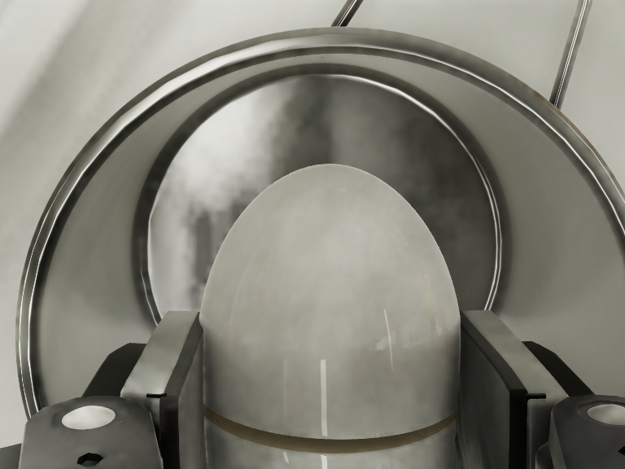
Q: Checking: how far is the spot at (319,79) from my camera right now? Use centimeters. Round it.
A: ~17 cm
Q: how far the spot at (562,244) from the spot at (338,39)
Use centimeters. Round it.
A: ~6 cm
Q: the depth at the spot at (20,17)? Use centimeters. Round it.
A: ~14 cm
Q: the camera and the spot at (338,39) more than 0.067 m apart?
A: yes
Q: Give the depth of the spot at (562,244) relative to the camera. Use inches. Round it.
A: ~6 in
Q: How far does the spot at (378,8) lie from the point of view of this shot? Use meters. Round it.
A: ~0.17 m
